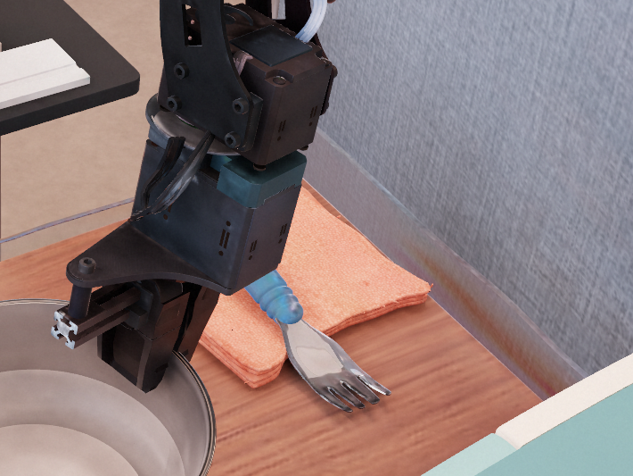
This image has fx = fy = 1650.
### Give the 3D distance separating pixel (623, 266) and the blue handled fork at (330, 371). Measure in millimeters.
160

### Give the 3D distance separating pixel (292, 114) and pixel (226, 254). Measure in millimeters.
54

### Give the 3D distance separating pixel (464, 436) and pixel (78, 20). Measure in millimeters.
362

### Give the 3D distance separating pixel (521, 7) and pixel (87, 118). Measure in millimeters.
1309

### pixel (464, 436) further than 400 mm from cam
Yes

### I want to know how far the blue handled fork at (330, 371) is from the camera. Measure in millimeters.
712

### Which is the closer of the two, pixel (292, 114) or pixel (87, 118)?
pixel (292, 114)

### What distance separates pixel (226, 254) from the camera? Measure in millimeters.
534

